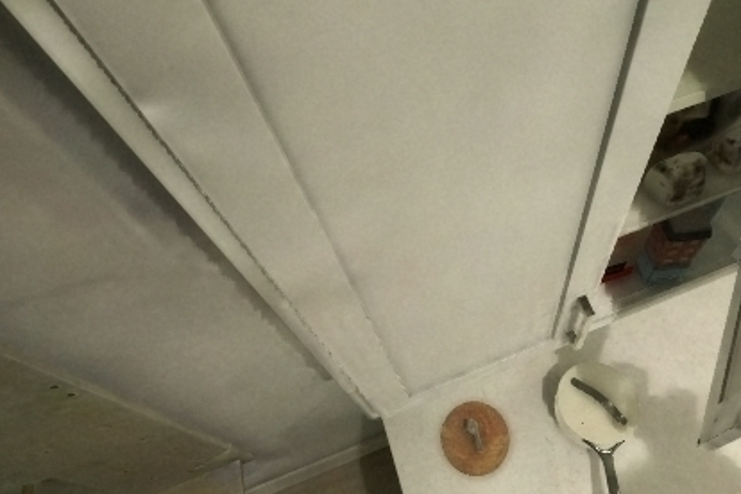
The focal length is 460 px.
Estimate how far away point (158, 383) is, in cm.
107.4
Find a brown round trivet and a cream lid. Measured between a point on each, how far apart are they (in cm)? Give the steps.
Brown round trivet: pixel (455, 434), depth ≈ 126.0 cm
Cream lid: pixel (605, 410), depth ≈ 115.8 cm
Offset across the image ≈ 38.8 cm
Depth offset = 126.0 - 115.8 = 10.2 cm
Distance = √(offset across the image² + depth offset²) = √(38.8² + 10.2²) = 40.1 cm
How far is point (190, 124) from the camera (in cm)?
26.5
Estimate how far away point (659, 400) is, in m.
1.266
